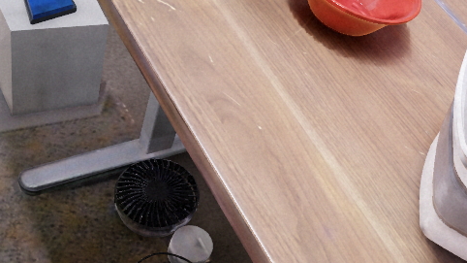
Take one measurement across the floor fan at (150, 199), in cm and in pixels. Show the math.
Real size ~ 21.0 cm
Edges: (121, 218), (191, 173)
Size in the image = sqrt((191 - 121)**2 + (218 - 173)**2) = 83 px
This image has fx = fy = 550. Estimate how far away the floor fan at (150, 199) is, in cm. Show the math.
Distance from the camera = focal length * real size / size in the image = 550 * 21.0 / 83 = 139.2 cm
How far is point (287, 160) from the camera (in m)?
0.502
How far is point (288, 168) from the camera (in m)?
0.497
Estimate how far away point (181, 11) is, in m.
0.575
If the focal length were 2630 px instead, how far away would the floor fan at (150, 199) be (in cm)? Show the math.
Distance from the camera = focal length * real size / size in the image = 2630 * 21.0 / 83 = 665.4 cm
